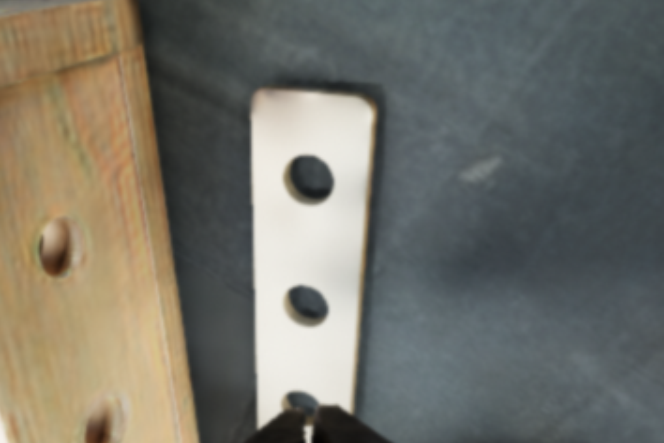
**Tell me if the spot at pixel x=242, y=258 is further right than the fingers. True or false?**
False

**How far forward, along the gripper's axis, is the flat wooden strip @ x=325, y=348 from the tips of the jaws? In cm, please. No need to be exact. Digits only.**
4

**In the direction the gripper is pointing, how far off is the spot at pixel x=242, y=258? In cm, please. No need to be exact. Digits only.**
5

